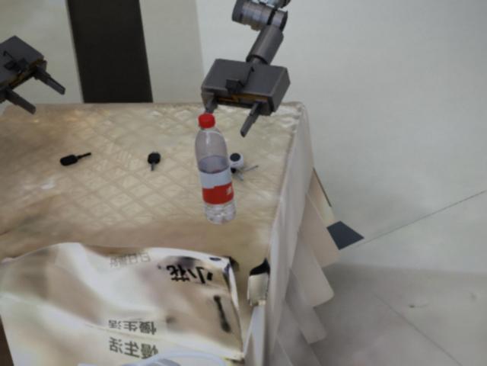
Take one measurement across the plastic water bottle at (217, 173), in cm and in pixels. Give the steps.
Real span: about 6.1 cm
Endpoints: (199, 176), (231, 171)
Span in pixels = sqrt((231 - 199)^2 + (176 - 171)^2) = 32 px
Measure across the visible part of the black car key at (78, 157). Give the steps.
Real span: about 6.9 cm
Endpoints: (61, 163), (91, 153)
Span in pixels = sqrt((91 - 61)^2 + (163 - 153)^2) = 32 px
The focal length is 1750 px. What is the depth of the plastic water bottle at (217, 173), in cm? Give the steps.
Distance = focal length * real span / span in pixels = 1750 * 6.1 / 32 = 333.6 cm
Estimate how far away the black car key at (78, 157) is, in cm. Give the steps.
Distance = focal length * real span / span in pixels = 1750 * 6.9 / 32 = 377.3 cm
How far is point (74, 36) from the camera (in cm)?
394.5
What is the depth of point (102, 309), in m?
2.973
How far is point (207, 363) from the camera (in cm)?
291.4
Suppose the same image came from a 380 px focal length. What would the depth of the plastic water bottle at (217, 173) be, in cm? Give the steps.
Distance = focal length * real span / span in pixels = 380 * 6.1 / 32 = 72.4 cm
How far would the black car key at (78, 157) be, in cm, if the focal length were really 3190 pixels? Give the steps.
Distance = focal length * real span / span in pixels = 3190 * 6.9 / 32 = 687.8 cm
